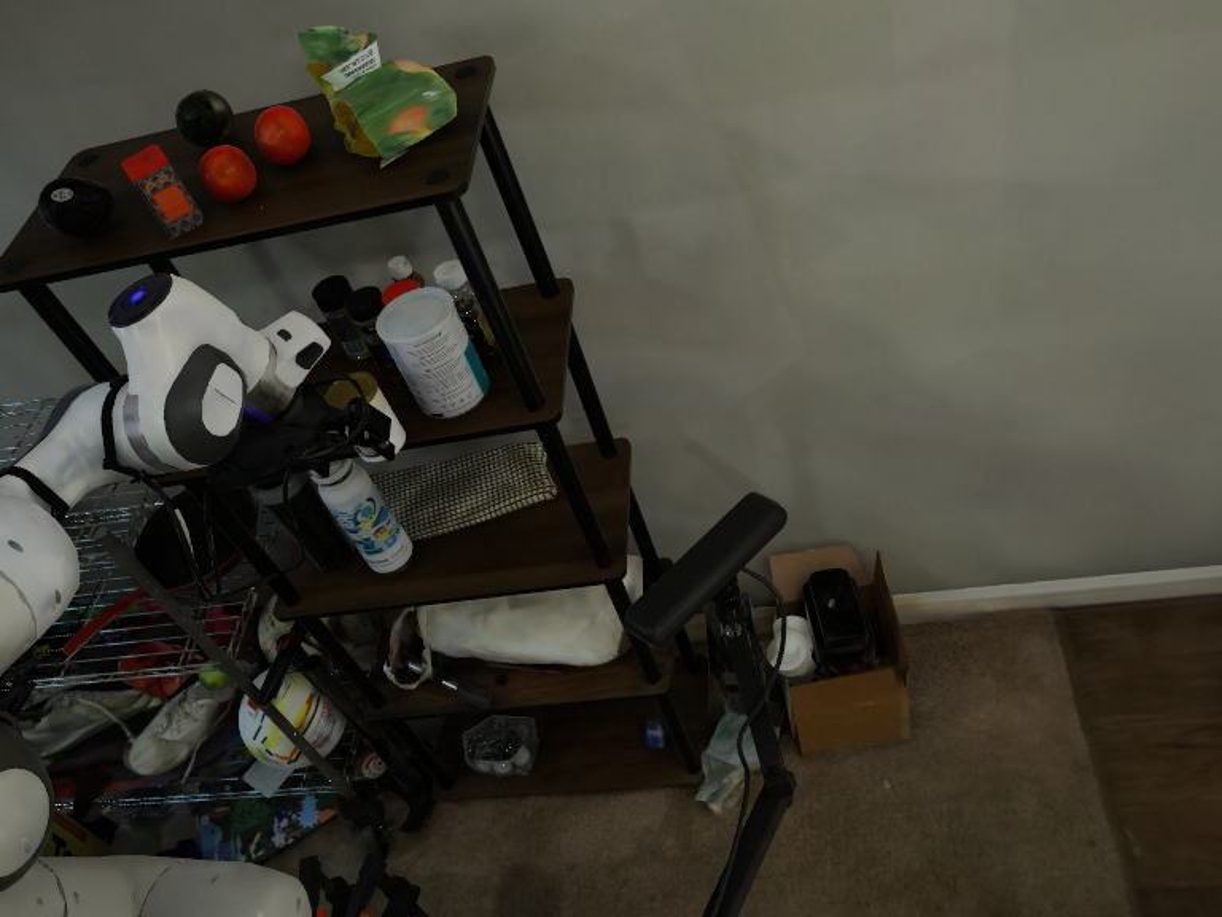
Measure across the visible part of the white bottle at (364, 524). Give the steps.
Physical span ≈ 7.5 cm
Opposite edges: (348, 536), (389, 508)
Apparent span = √((389 − 348)² + (536 − 508)²) = 50 px
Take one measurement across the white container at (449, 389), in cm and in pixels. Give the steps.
Physical span ≈ 9.9 cm
Opposite edges: (409, 386), (477, 353)
Apparent span = √((477 − 409)² + (386 − 353)²) = 76 px
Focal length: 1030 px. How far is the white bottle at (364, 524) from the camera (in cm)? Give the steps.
Depth = focal length × physical span ÷ apparent span = 1030 × 7.5 ÷ 50 = 154.5 cm
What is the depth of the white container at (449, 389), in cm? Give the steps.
Depth = focal length × physical span ÷ apparent span = 1030 × 9.9 ÷ 76 = 134.2 cm
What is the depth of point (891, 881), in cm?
187.1
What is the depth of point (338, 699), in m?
1.97
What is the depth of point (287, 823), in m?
2.23
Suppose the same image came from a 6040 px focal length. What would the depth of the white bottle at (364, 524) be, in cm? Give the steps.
Depth = focal length × physical span ÷ apparent span = 6040 × 7.5 ÷ 50 = 906.0 cm
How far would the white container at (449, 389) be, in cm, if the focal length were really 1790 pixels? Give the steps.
Depth = focal length × physical span ÷ apparent span = 1790 × 9.9 ÷ 76 = 233.2 cm
